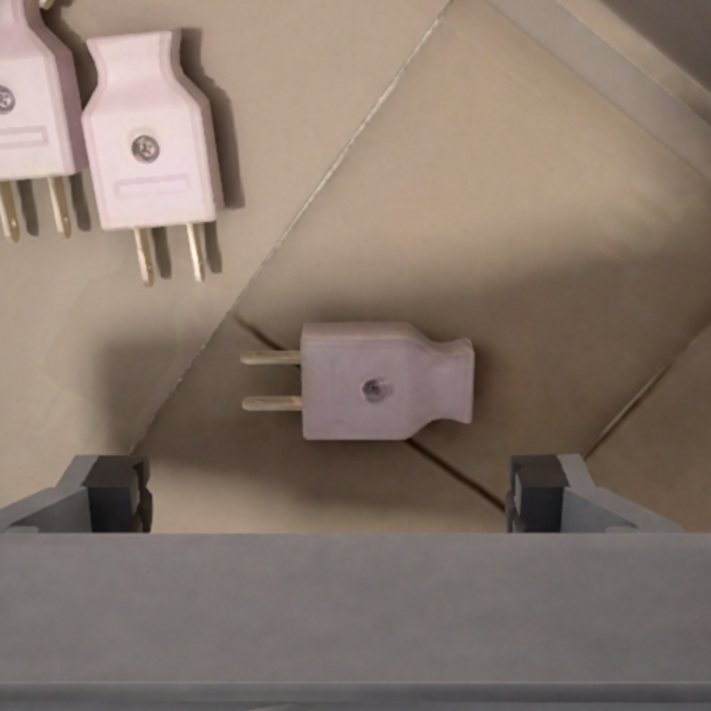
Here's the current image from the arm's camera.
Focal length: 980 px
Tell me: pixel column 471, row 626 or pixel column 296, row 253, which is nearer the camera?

pixel column 471, row 626

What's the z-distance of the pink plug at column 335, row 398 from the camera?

9.6 inches

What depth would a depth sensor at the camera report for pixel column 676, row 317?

9.9 inches

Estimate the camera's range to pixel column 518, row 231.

9.6 inches

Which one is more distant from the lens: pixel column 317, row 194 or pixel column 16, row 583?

pixel column 317, row 194

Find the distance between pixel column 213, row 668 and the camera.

4.9 inches

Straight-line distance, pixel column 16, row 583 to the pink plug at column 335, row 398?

4.5 inches

